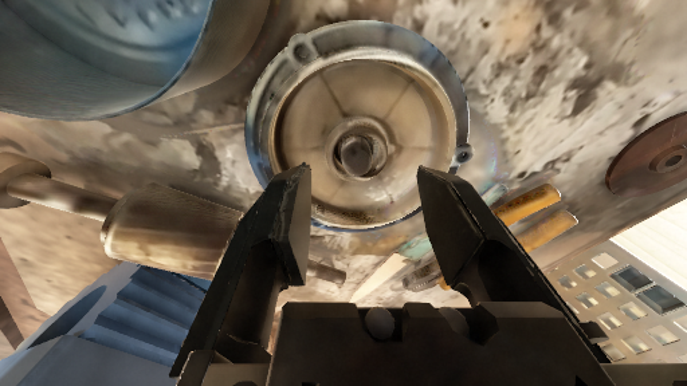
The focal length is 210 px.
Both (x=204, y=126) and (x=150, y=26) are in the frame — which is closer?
(x=150, y=26)

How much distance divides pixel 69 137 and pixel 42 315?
283mm

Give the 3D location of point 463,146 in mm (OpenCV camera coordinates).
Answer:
(63, -24, 110)

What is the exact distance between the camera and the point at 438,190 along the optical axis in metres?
0.08

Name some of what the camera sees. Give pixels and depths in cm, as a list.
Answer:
- reddish-brown round disc (660, 154): 12.8 cm
- motor rotor (169, 228): 11.4 cm
- yellow handled pliers (542, 199): 13.7 cm
- short dark cylinder (354, 146): 10.6 cm

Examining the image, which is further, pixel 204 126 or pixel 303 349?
pixel 204 126

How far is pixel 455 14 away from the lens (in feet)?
0.30

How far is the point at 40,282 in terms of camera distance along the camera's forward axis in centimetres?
20.0

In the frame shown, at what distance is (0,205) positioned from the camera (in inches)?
4.19

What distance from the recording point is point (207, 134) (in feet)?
0.40

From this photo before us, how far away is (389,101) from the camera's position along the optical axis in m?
0.11

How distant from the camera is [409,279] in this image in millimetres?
197

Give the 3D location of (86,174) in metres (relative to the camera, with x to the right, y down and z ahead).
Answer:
(-0.165, -0.012, 0.135)

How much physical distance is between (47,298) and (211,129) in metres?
0.29

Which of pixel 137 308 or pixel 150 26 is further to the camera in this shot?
pixel 137 308

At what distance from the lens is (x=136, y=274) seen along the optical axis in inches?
5.70

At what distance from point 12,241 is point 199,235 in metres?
0.19

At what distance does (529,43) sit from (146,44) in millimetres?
177
